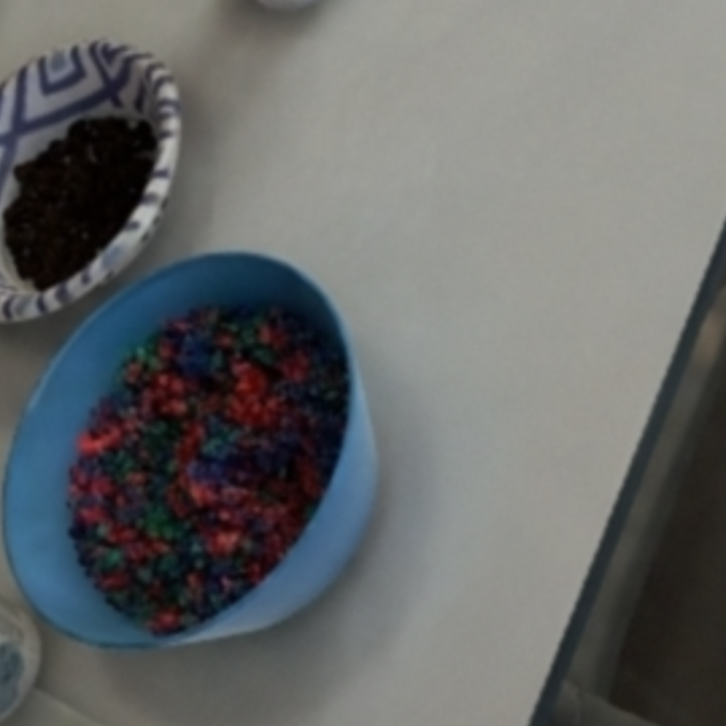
how about the blue bowl at [47, 530], is it farther than 200 centimetres from the camera
True or false?
false
How far from the camera would you say the point at [17, 155] is (cm)? A rough figure will do. Write numbers in words.
one hundred twenty-three centimetres
Estimate, in the real 3D scene, the distance from the point at [492, 273] to the blue bowl at [47, 530]. Give it in cm. A rough figure will do. Write numbers in words.
twenty-two centimetres
camera to the point at [700, 106] distance pls
Give it in cm. A rough figure will do. Write numbers in words.
one hundred three centimetres
how far the point at [708, 120] from the point at [365, 721]
Give it in cm. A rough figure will do. Write numbers in words.
twenty-eight centimetres
